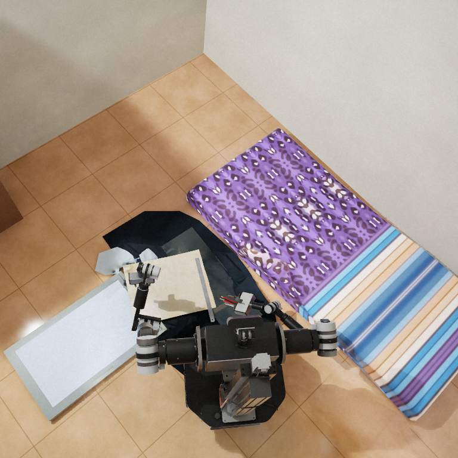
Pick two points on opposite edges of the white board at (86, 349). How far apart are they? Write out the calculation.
Physical size ≈ 48.8 cm
Edges: (61, 311), (106, 377)
Size in pixels = √((106 − 61)² + (377 − 311)²) = 80 px
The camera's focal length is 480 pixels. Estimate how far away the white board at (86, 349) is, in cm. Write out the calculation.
Distance = focal length × physical size / size in pixels = 480 × 48.8 / 80 = 292.8 cm
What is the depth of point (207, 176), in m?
3.290
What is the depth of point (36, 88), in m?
3.019
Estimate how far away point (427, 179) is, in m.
2.915
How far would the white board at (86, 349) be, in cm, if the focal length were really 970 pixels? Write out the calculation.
Distance = focal length × physical size / size in pixels = 970 × 48.8 / 80 = 591.7 cm
